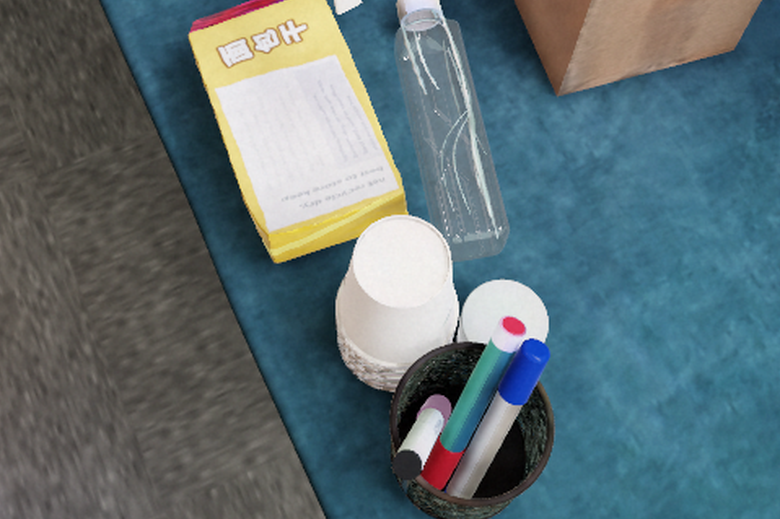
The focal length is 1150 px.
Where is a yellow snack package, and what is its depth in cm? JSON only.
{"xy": [276, 65], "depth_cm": 76.6}
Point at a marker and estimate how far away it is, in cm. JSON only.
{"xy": [492, 431], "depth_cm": 64.5}
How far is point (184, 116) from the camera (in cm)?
82.2
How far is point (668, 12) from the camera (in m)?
0.75
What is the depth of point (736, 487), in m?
0.70
